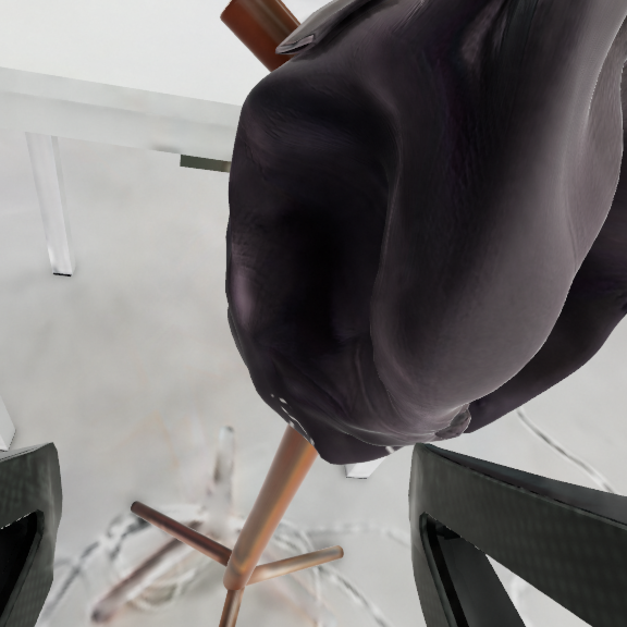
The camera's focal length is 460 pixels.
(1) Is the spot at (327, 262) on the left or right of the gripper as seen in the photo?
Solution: Right
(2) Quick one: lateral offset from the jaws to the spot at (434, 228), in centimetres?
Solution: 4.2 centimetres to the right
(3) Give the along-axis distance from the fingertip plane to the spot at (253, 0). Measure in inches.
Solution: 3.8 inches
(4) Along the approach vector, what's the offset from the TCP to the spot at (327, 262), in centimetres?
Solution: 8.8 centimetres
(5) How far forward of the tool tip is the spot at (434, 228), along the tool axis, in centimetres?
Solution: 2.5 centimetres
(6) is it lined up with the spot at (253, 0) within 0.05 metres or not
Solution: No
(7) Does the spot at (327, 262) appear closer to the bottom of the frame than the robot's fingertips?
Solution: No
